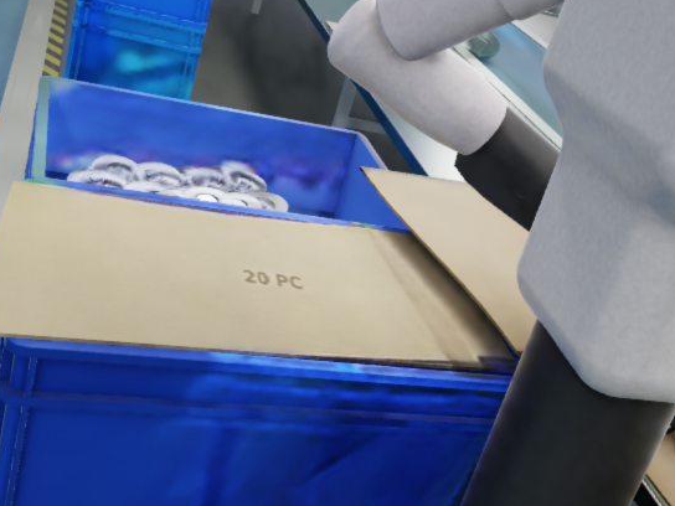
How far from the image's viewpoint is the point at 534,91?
238.1cm

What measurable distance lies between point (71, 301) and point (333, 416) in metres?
0.317

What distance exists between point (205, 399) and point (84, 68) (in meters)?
1.597

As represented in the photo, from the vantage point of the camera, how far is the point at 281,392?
1.096 m

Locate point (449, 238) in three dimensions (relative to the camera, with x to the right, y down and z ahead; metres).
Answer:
(0.159, -0.020, 1.367)

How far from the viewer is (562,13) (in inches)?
28.67

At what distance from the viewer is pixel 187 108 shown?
5.856 feet

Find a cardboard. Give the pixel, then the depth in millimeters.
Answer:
[57,249], 1150 millimeters

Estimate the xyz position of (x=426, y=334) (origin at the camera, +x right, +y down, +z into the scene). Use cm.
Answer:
(11.1, 10.1, 120.6)

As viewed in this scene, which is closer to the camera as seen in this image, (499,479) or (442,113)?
(499,479)

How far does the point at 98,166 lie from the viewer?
171.1 centimetres

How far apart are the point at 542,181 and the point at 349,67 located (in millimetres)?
247

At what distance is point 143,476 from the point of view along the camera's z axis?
1106mm

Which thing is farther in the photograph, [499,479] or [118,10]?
[118,10]

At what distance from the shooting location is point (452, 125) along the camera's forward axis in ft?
3.279

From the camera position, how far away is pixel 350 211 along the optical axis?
6.136 feet

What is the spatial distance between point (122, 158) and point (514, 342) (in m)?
0.894

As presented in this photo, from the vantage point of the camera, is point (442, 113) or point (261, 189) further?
point (261, 189)
